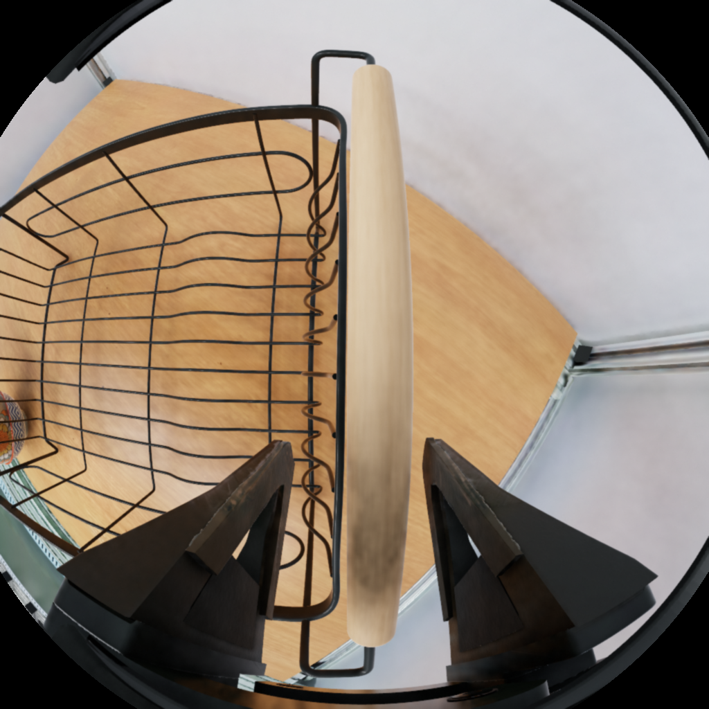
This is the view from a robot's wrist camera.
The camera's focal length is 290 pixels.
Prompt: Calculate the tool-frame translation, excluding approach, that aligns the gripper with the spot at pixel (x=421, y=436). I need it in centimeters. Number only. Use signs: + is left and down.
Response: [-6, +13]

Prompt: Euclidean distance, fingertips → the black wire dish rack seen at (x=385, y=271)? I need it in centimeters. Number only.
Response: 6

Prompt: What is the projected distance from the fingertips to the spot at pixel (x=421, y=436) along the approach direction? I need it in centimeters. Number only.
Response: 14

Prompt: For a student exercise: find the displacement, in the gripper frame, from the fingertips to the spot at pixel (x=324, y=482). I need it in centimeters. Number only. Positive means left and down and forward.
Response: [+3, +16, +11]

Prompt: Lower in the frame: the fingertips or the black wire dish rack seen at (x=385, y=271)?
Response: the fingertips

